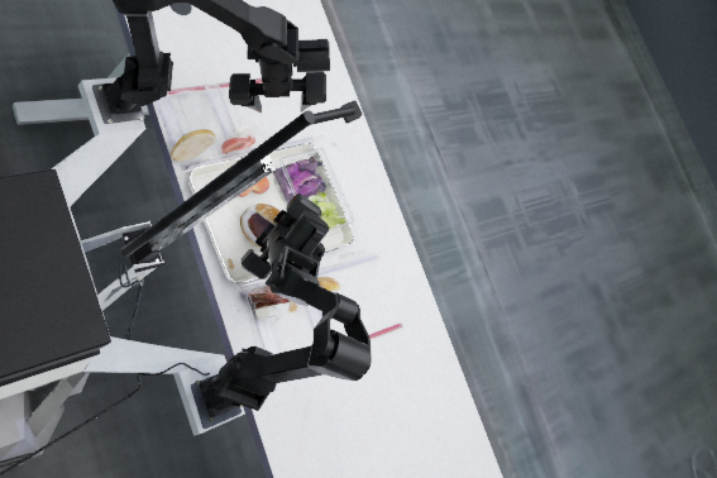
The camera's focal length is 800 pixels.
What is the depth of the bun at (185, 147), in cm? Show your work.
True size ≈ 9.6 cm
Edge pixels: (170, 155), (213, 134)
Size in the image = sqrt((213 - 170)^2 + (155 - 134)^2) = 48 px
Distance from the camera = focal length * true size / size in the image = 800 * 9.6 / 48 = 160.0 cm
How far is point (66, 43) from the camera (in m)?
2.483
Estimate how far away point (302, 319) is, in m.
1.678
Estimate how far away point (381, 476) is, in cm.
164.5
